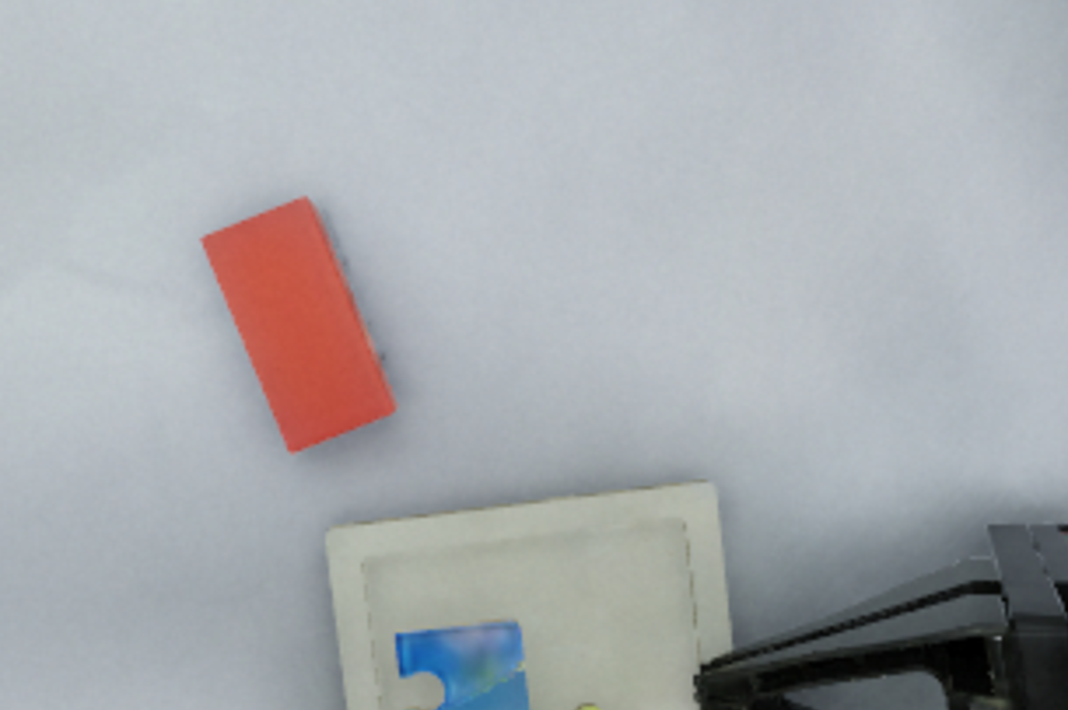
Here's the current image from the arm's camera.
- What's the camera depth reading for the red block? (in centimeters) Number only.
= 19.8
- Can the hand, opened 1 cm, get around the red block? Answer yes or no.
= no
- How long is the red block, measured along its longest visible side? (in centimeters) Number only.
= 6.0
